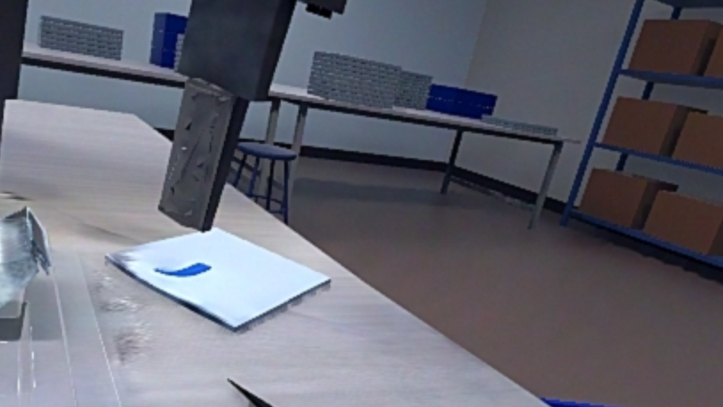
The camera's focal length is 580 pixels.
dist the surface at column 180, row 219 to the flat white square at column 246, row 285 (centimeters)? 21.7
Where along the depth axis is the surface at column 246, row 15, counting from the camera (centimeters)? 14.8
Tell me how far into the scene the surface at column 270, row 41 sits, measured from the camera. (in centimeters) 14.7
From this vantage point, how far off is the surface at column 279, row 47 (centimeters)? 15.3
